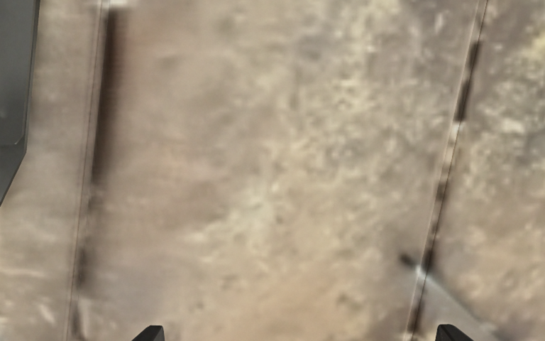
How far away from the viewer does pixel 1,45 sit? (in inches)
7.6 inches
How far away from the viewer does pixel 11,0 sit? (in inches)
7.5 inches
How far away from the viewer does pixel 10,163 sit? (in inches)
8.0 inches
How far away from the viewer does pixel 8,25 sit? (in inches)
7.6 inches
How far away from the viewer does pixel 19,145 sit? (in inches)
7.9 inches
